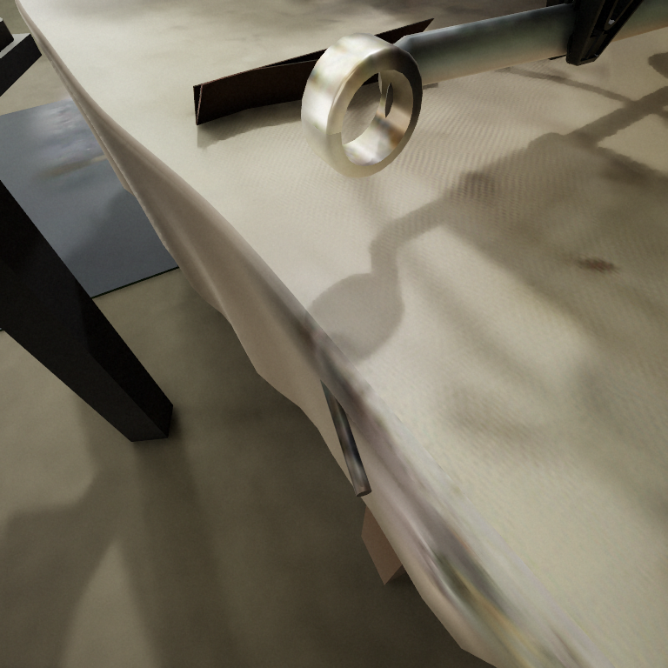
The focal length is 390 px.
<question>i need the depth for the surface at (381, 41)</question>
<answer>Looks like 75 millimetres.</answer>
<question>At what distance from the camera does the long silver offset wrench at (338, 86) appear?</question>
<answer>Looks like 72 millimetres.</answer>
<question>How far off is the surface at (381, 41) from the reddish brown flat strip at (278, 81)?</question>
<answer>Around 107 millimetres, point to point.</answer>
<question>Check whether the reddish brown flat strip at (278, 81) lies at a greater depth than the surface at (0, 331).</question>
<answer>No.</answer>
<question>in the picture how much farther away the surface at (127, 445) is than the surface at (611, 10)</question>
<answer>My estimate is 325 millimetres.</answer>
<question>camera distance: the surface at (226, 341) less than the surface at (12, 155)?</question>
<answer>Yes.</answer>
